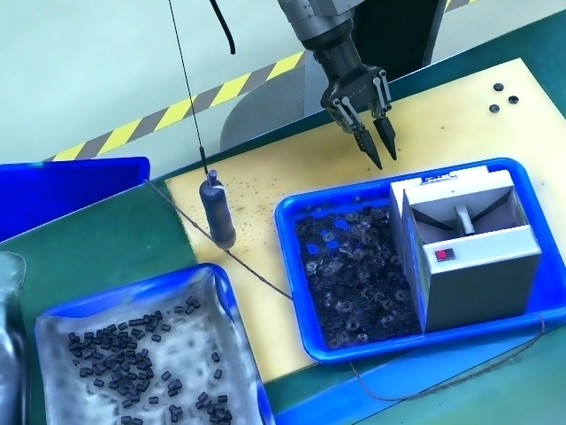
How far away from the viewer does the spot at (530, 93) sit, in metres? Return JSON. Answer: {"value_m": 1.39}
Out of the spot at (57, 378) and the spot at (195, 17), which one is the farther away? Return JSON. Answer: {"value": "spot at (195, 17)"}
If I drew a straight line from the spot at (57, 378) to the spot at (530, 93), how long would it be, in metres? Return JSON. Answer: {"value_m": 0.77}
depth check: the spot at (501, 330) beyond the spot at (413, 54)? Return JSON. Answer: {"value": false}
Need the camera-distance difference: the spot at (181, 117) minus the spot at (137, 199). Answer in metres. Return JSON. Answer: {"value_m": 1.11}
